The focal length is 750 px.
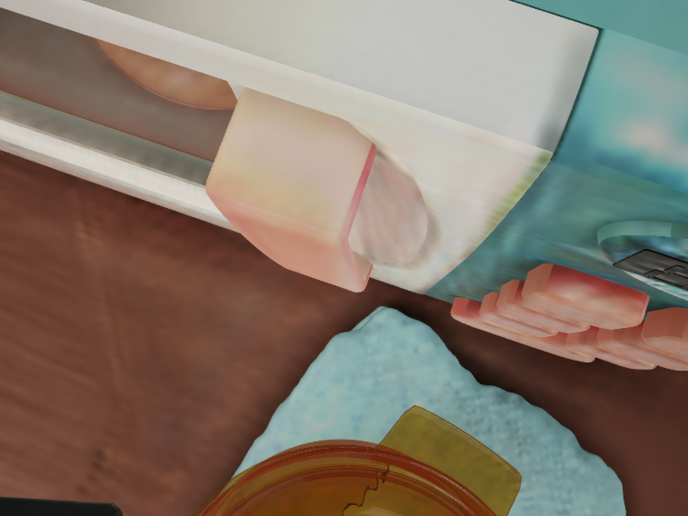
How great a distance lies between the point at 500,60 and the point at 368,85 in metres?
0.01

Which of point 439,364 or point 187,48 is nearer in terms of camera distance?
point 187,48

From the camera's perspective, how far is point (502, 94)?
68 mm

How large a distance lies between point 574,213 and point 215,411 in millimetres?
154

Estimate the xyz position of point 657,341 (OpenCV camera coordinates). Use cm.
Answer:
(5.0, 1.3, 12.0)

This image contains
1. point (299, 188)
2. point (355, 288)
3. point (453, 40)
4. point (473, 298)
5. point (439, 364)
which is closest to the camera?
point (453, 40)

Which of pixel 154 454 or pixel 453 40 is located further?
pixel 154 454

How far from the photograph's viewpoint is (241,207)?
0.09m

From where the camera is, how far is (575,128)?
0.223ft

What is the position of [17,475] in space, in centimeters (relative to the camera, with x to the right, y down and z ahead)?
(-9.4, 6.3, 21.5)

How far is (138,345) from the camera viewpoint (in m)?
0.22

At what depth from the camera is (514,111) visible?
68 mm

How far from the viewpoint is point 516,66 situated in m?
0.07

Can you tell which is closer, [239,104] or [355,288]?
[239,104]

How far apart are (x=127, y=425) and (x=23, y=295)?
0.05 m

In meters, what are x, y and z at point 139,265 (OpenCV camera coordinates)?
(-0.061, 0.002, 0.223)

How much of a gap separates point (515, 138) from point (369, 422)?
0.15 meters

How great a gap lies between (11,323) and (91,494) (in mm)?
55

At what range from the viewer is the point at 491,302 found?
0.525 ft

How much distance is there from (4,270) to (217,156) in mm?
158

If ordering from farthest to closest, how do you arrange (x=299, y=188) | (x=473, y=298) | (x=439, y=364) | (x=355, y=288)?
(x=439, y=364)
(x=473, y=298)
(x=355, y=288)
(x=299, y=188)

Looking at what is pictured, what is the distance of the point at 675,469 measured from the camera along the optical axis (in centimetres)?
21.2

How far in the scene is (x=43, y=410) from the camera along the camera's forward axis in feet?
0.71
